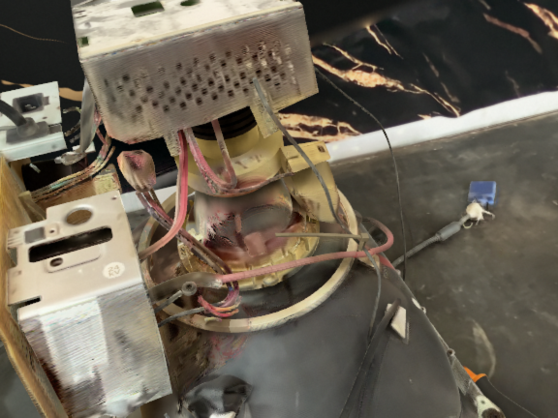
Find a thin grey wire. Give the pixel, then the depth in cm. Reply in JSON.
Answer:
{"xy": [266, 106], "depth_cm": 24.8}

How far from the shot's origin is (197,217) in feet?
1.113

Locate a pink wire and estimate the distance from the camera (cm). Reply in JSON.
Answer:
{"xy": [263, 271], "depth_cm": 29.7}

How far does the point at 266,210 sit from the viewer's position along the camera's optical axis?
324mm

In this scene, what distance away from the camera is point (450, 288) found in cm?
54.3

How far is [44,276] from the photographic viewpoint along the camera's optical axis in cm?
23.4

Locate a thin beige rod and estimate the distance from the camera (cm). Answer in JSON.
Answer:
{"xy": [365, 237], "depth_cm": 30.8}

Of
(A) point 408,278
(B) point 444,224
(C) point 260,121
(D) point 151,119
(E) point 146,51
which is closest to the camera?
(E) point 146,51

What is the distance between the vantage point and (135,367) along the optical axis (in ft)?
0.868

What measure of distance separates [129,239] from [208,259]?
0.176 feet

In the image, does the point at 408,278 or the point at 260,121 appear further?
the point at 408,278

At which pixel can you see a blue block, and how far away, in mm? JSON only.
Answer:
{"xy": [483, 192], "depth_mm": 639}

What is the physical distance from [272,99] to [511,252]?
0.435 metres

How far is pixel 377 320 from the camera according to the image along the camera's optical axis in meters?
0.343

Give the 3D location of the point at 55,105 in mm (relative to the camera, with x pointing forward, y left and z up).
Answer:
(326, 142, 66)

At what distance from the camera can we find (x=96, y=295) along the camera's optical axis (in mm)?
224

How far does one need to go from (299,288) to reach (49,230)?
0.161 meters

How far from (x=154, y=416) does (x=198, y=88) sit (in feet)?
0.742

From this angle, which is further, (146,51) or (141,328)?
(141,328)

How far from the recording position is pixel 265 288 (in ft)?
1.113

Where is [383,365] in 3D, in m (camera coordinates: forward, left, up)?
(0.333, -0.070, -0.105)
